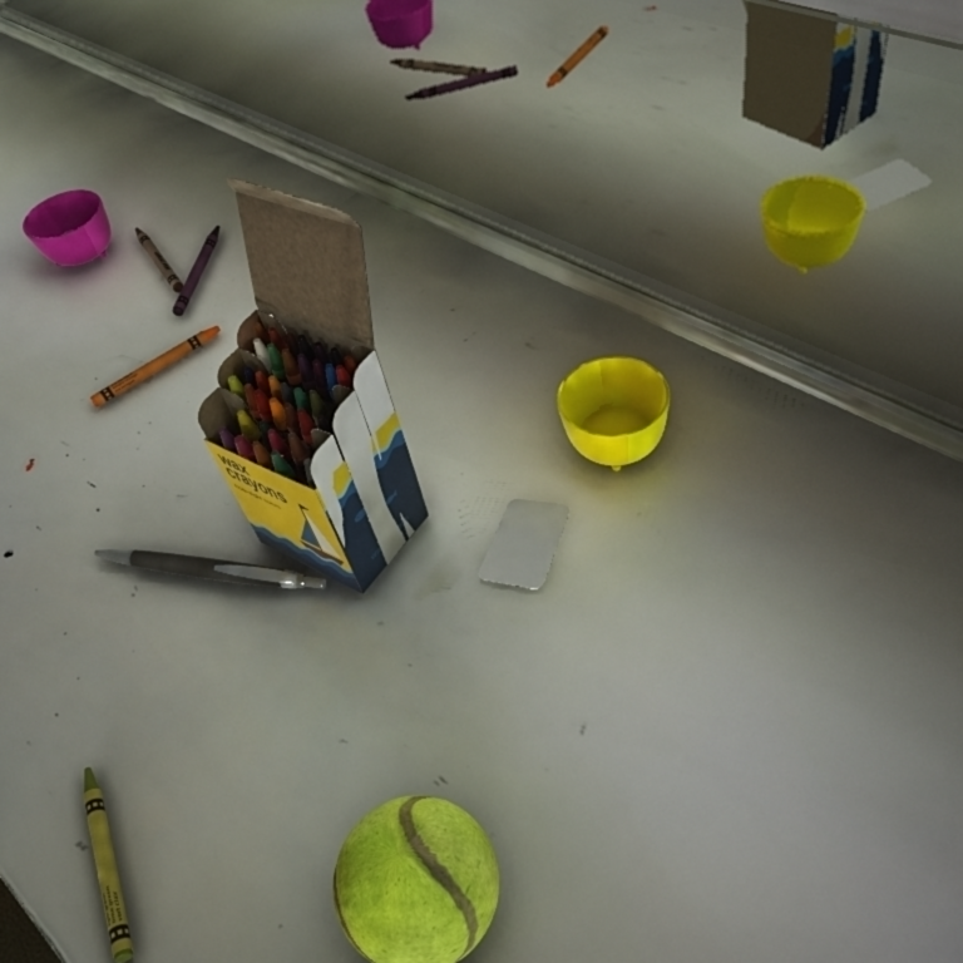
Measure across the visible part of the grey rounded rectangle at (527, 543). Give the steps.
Real span ≈ 3.4 cm
Endpoints: (495, 531), (554, 553)
Span in pixels = √((554 - 495)² + (553 - 531)²) = 63 px
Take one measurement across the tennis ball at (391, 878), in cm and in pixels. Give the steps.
Real span ≈ 6.1 cm
Endpoints: (333, 878), (498, 878)
Span in pixels = 498 - 333 = 165 px
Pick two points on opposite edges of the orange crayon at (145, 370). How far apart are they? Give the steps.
Real span ≈ 9.2 cm
Endpoints: (92, 402), (219, 327)
Span in pixels = √((219 - 92)² + (402 - 327)²) = 147 px
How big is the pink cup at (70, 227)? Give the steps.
Real span ≈ 5.5 cm
Endpoints: (30, 239), (107, 218)
Span in pixels = √((107 - 30)² + (239 - 218)²) = 80 px
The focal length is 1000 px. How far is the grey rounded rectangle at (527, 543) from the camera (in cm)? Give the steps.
Distance from the camera = focal length × real span / span in pixels = 1000 × 3.4 / 63 = 54.0 cm
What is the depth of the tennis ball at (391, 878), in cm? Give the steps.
Distance from the camera = focal length × real span / span in pixels = 1000 × 6.1 / 165 = 37.0 cm
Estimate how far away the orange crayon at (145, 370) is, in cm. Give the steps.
Distance from the camera = focal length × real span / span in pixels = 1000 × 9.2 / 147 = 62.6 cm
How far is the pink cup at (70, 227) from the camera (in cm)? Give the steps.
Distance from the camera = focal length × real span / span in pixels = 1000 × 5.5 / 80 = 68.8 cm
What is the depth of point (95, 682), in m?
0.501
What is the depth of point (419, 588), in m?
0.505
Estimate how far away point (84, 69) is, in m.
0.942
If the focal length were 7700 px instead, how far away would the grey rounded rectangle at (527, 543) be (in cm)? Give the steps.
Distance from the camera = focal length × real span / span in pixels = 7700 × 3.4 / 63 = 415.6 cm
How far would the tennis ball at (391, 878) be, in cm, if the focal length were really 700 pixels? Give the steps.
Distance from the camera = focal length × real span / span in pixels = 700 × 6.1 / 165 = 25.9 cm
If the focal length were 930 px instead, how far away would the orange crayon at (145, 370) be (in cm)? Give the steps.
Distance from the camera = focal length × real span / span in pixels = 930 × 9.2 / 147 = 58.2 cm
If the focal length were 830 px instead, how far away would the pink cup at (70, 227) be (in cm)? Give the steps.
Distance from the camera = focal length × real span / span in pixels = 830 × 5.5 / 80 = 57.1 cm
